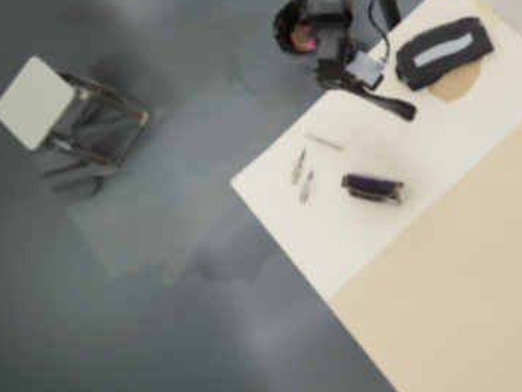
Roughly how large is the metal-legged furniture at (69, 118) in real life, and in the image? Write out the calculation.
Real size ≈ 56.1 cm
Edge pixels: (13, 80), (121, 153)
Apparent size = √((121 − 13)² + (153 − 80)²) = 130 px
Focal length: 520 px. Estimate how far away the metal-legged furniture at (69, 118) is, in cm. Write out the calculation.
Depth = focal length × real size ÷ apparent size = 520 × 56.1 ÷ 130 = 224.4 cm
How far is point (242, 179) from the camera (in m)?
1.51
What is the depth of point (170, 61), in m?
2.54
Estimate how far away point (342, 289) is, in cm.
137.7
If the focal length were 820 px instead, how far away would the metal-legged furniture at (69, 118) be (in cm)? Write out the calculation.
Depth = focal length × real size ÷ apparent size = 820 × 56.1 ÷ 130 = 353.9 cm
